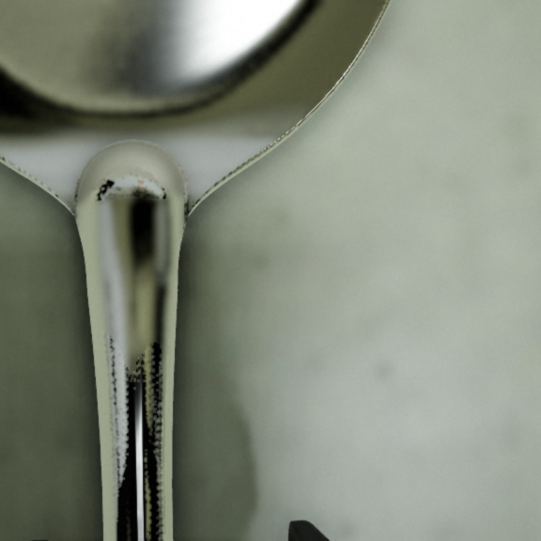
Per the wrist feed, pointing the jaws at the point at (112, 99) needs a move up.
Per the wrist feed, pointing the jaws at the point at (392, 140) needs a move up.
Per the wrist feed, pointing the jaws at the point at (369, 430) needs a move up.
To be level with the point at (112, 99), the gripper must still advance 0.033 meters.
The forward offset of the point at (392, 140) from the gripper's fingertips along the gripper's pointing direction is 0.034 meters.
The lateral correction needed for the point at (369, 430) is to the right.
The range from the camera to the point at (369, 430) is 0.122 meters.
